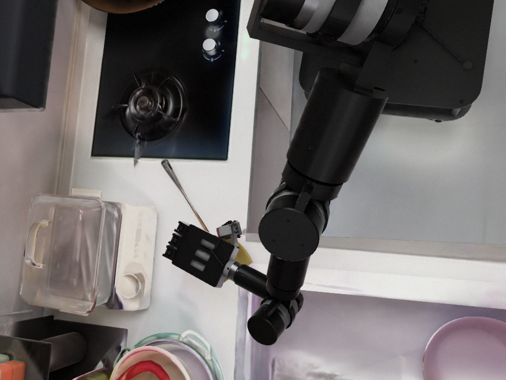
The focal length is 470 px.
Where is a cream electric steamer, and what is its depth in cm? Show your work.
Position in the image: (133, 287)
Edges: (122, 310), (130, 203)
Size in the image = √((130 - 122)² + (310 - 203)²) = 107 px
True size ≈ 28.4 cm
Depth = focal length · true size / size in the image = 470 · 28.4 / 107 = 124.7 cm
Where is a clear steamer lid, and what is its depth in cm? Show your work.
Position in the image: (47, 281)
Edges: (55, 307), (67, 196)
Size in the image = √((67 - 55)² + (307 - 196)²) = 112 px
True size ≈ 27.7 cm
Depth = focal length · true size / size in the image = 470 · 27.7 / 112 = 116.2 cm
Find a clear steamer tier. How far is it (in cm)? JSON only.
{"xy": [103, 265], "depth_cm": 117.7}
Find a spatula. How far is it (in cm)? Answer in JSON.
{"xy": [174, 177], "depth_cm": 132.0}
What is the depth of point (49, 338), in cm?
123.5
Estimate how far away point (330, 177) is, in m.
0.701
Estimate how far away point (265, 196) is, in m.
1.579
